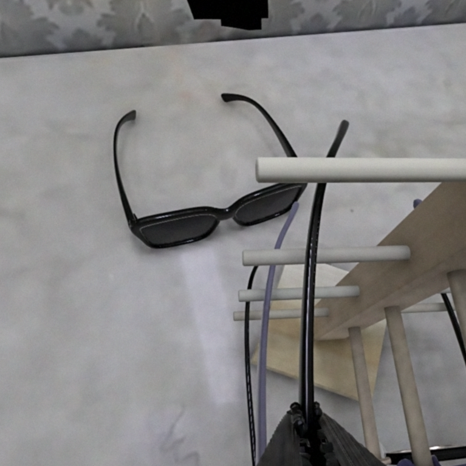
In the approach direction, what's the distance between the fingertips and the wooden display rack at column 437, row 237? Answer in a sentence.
The fingertips would come level with the wooden display rack at column 437, row 237 after a forward move of 0.047 metres.
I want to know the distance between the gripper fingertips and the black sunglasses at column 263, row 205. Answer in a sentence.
The gap from the gripper tips to the black sunglasses at column 263, row 205 is around 0.250 metres.
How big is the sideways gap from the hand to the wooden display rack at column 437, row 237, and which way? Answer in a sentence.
Taken left-right from the claw, the wooden display rack at column 437, row 237 is located 0.049 metres to the right.
